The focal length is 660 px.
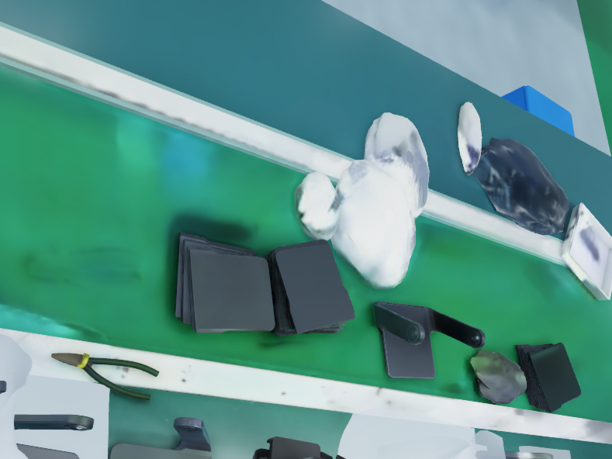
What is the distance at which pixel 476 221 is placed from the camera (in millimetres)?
1558

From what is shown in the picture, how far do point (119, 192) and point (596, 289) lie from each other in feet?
4.209

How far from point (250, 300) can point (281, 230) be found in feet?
0.592

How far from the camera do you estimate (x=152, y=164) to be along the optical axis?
1.104 meters

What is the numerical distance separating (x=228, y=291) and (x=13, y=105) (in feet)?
1.404

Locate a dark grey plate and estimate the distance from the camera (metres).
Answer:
(227,296), 1.059 metres

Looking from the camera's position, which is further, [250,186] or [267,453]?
[250,186]

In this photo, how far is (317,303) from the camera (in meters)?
1.137

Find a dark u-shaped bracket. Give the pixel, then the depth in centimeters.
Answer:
[407,329], 117.5 centimeters

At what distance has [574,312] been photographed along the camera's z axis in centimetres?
168.6

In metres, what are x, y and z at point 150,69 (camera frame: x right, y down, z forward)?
(-0.271, -0.278, 1.158)

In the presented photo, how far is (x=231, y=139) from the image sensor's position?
120.8 cm

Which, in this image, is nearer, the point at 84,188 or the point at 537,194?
the point at 84,188

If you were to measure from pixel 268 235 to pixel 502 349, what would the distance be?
630 millimetres

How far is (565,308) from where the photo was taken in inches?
65.63

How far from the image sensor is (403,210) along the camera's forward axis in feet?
4.370

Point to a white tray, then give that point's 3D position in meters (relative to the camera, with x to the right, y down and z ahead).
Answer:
(583, 232), at (0.779, 0.010, 1.828)

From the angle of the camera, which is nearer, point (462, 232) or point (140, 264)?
point (140, 264)

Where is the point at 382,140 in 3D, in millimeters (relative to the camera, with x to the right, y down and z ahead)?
(162, -188, 1391)

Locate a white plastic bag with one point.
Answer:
(396,198)

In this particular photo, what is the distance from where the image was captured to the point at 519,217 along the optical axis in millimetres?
1651
